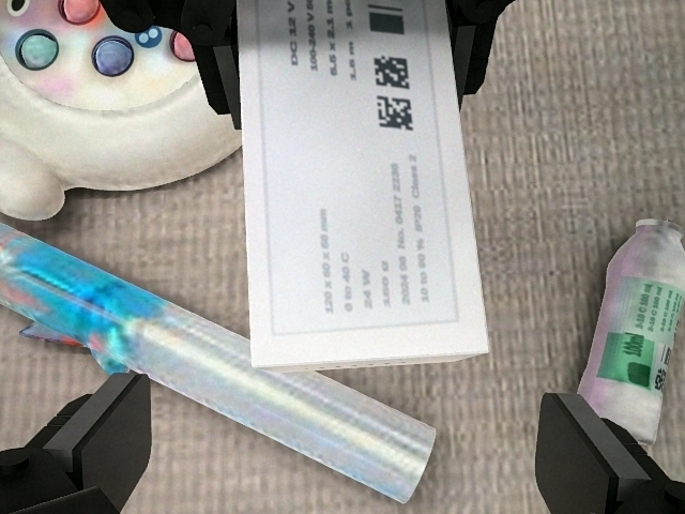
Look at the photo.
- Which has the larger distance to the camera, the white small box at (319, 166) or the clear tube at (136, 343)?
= clear tube
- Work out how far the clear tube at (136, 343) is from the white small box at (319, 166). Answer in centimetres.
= 20.9
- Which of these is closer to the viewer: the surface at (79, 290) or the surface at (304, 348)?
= surface at (304, 348)
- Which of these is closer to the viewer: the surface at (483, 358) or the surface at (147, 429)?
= surface at (147, 429)
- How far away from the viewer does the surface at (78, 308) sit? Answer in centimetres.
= 35.2
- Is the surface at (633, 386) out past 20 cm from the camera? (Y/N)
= Y
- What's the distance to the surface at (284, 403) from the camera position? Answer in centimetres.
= 34.1
